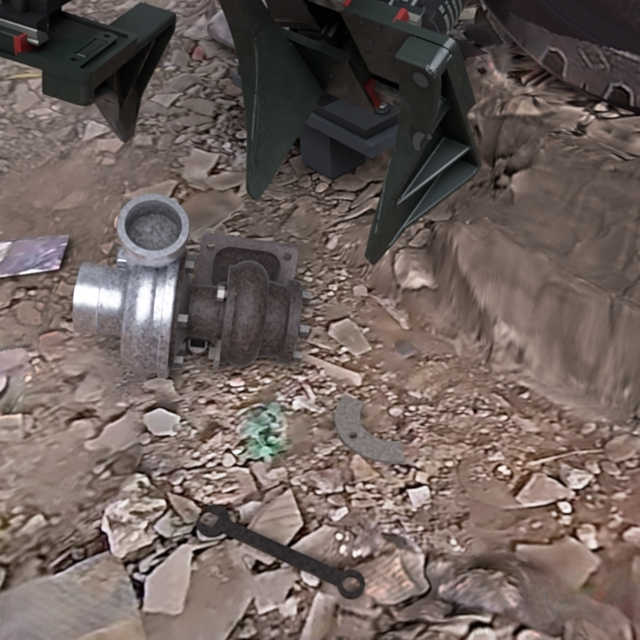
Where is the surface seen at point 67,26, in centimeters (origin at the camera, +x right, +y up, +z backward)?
(-11.5, 13.4, -31.3)

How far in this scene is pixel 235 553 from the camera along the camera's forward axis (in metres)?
0.46

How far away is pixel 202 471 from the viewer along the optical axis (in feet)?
1.69

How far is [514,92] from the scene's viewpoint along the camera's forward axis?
865 mm

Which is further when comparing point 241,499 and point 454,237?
point 454,237

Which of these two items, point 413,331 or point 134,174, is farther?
point 134,174

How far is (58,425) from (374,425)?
252 mm

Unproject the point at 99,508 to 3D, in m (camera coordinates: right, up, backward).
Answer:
(-0.158, -0.135, -0.491)

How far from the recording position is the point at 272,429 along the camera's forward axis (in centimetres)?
55.0

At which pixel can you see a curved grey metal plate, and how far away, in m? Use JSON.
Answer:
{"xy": [365, 440], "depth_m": 0.532}

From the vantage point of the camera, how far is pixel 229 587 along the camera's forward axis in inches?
17.52

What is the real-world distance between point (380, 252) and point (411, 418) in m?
0.22

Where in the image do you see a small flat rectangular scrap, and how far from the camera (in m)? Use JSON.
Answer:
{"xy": [28, 250], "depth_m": 0.713}

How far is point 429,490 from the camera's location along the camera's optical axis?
0.50m

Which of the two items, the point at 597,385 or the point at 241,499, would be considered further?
the point at 597,385

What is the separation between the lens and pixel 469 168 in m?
0.37

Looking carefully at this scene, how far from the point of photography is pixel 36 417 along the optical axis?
55.5 cm

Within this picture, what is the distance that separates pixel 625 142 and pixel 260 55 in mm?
550

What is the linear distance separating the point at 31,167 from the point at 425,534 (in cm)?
67.2
